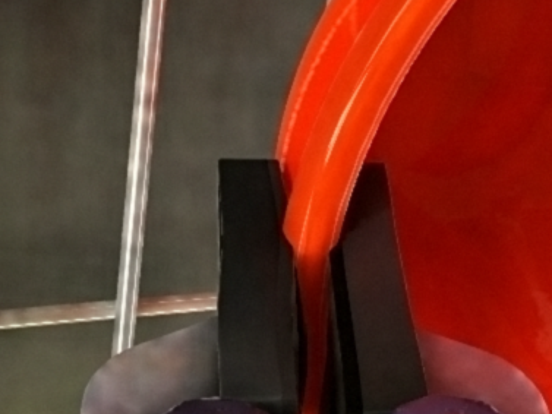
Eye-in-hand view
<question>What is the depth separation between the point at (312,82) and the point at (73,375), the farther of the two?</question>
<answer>Seen from the camera, the point at (73,375) lies further off than the point at (312,82) by about 0.103 m.</answer>
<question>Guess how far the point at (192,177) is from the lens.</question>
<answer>The z-distance from the camera to the point at (192,177) is 0.215 m.</answer>
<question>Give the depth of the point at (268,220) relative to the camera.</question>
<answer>Along the camera's viewing axis, the point at (268,220) is 0.118 m out.</answer>
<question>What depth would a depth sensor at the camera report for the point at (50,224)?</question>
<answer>The estimated depth of the point at (50,224) from the camera is 0.208 m.</answer>
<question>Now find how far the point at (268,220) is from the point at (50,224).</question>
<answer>Measured point to point, the point at (50,224) and the point at (268,220) are 0.098 m apart.</answer>
